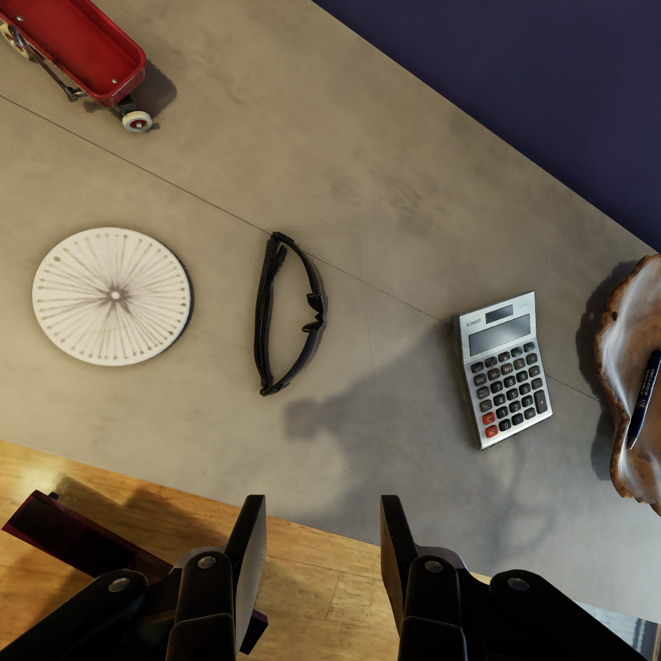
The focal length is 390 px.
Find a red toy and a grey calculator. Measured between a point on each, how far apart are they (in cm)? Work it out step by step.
Red toy: at (39, 22), depth ≈ 26.4 cm
Grey calculator: at (498, 411), depth ≈ 39.0 cm
Difference in the image plane ≈ 47.2 cm
Depth difference = 39.0 - 26.4 = 12.6 cm
Straight-line distance = √(difference in the image plane² + depth difference²) = √(47.2² + 12.6²) = 48.9 cm
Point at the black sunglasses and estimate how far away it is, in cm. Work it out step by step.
Position in the image: (313, 298)
Edge pixels: (286, 386), (292, 239)
Apparent span = √((292 - 286)² + (386 - 239)²) = 147 px
Physical span ≈ 11.9 cm
Depth = focal length · physical span / apparent span = 390 · 11.9 / 147 = 31.6 cm
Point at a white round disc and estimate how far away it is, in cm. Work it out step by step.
Position in the image: (108, 288)
Edge pixels: (111, 227), (111, 366)
Apparent span = 366 - 227 = 139 px
Physical span ≈ 10.3 cm
Depth = focal length · physical span / apparent span = 390 · 10.3 / 139 = 28.9 cm
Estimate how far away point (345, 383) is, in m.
0.35
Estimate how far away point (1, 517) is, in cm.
86.8
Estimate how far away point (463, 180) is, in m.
0.41
